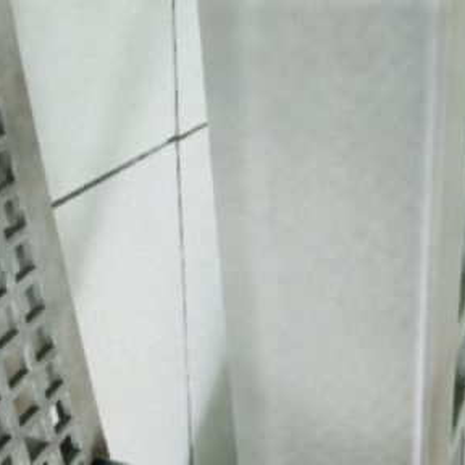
Exercise: find the lateral displacement from the fingertips to the spot at [84, 176]. Give it in m.

0.113 to the left

The gripper needs to line up with the grey grid shelf at [49, 322]; what side-to-side move does that take? Give it in m.

0.108 to the left

How far should the end effector advance along its axis to be level with the grey grid shelf at [49, 322]? Give it in m. Just the number.

0.239

How far forward must the end effector still travel before its fingertips draw level with the spot at [84, 176]? Give it in m. Just the number.

0.352

